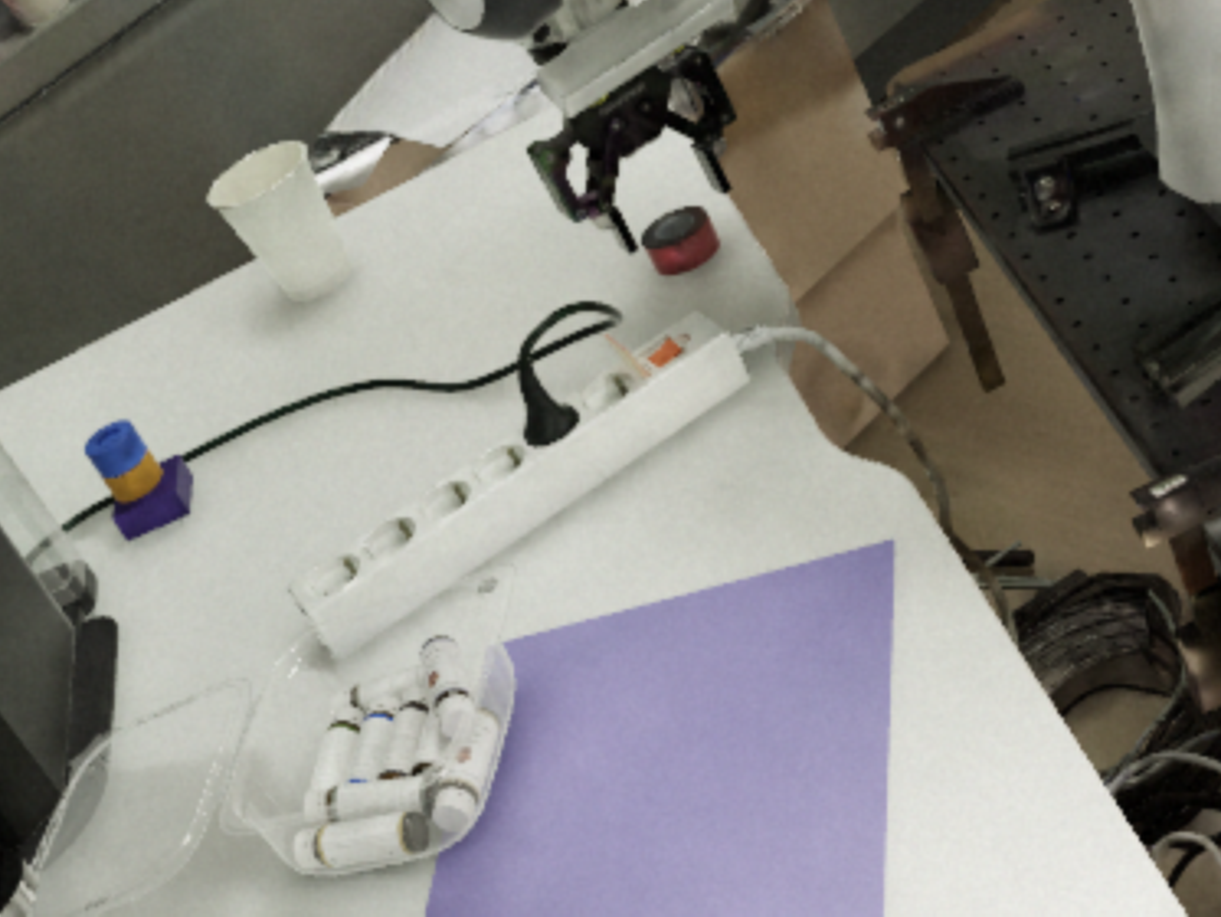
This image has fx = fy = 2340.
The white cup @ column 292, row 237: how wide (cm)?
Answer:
7 cm
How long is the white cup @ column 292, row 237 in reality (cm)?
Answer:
13 cm
